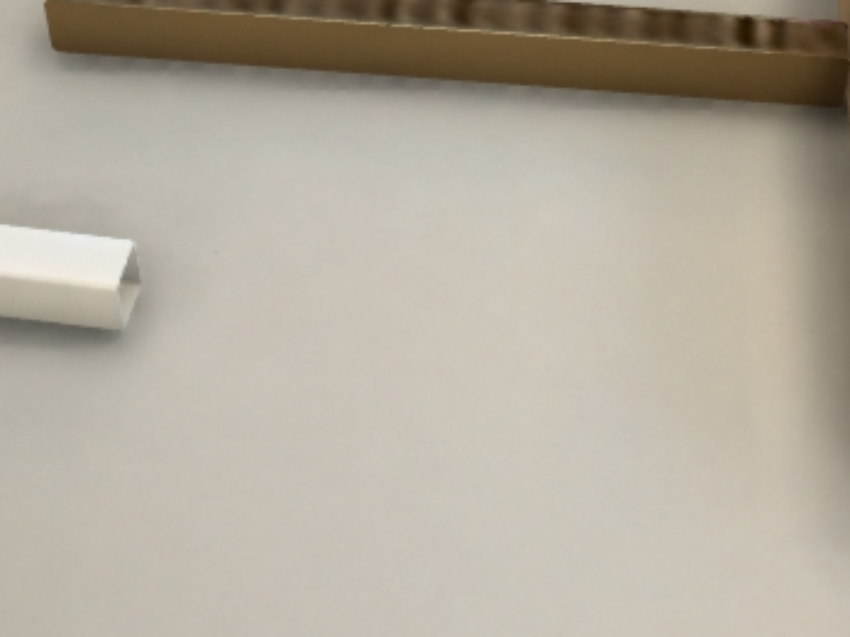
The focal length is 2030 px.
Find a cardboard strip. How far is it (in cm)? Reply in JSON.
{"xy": [814, 79], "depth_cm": 51.8}
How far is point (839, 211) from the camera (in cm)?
49.9
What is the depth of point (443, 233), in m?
0.485
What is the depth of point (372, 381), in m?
0.452
